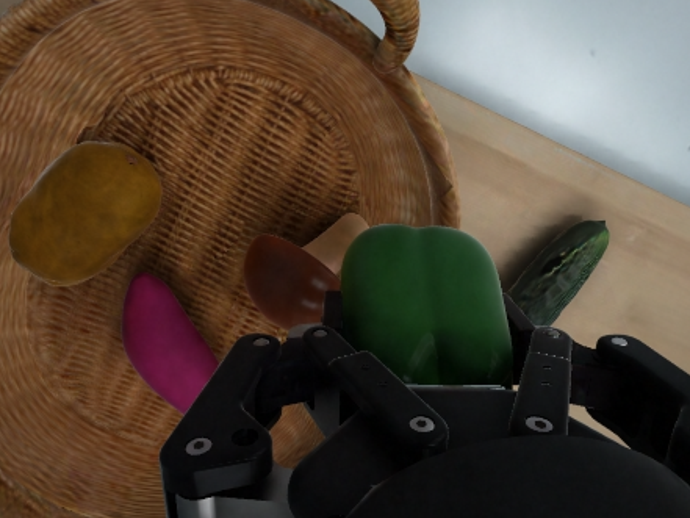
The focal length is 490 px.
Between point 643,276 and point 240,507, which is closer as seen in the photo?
point 240,507

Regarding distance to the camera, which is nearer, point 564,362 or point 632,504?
point 632,504

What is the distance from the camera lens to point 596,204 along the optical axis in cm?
33.5

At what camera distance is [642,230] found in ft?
1.125

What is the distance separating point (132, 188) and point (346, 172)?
12.3 cm

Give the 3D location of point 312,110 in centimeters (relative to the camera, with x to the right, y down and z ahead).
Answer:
(-1.9, -8.9, 29.4)

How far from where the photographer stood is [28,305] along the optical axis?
32.8cm

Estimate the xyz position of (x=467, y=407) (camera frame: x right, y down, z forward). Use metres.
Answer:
(0.032, 0.038, 0.127)

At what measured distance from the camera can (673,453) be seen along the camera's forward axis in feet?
0.374

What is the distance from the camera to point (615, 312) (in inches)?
14.30

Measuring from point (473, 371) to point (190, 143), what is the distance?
0.734 ft

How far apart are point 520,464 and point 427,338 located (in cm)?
8.5

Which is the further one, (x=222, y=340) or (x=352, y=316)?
(x=222, y=340)

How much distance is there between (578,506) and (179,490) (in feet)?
0.262

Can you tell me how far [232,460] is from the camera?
0.106 meters

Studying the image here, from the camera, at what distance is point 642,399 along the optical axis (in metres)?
0.150

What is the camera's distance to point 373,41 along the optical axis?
222 millimetres
